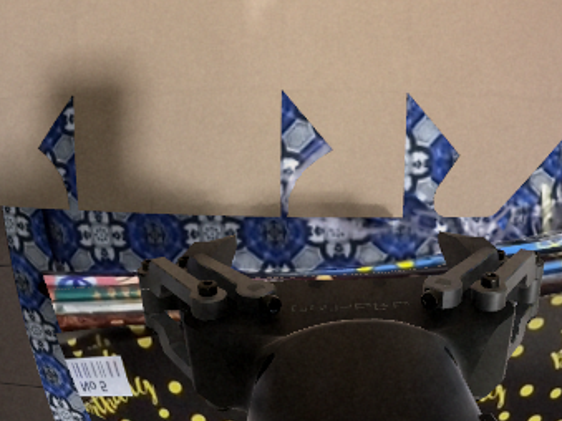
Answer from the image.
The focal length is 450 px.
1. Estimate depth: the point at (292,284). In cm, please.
14 centimeters
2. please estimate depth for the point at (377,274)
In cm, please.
26 centimeters
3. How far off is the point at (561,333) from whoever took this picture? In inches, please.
9 inches
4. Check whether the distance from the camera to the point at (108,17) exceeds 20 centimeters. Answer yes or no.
yes
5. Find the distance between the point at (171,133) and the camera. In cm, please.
26 centimeters
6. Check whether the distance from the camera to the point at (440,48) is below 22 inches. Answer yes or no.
yes
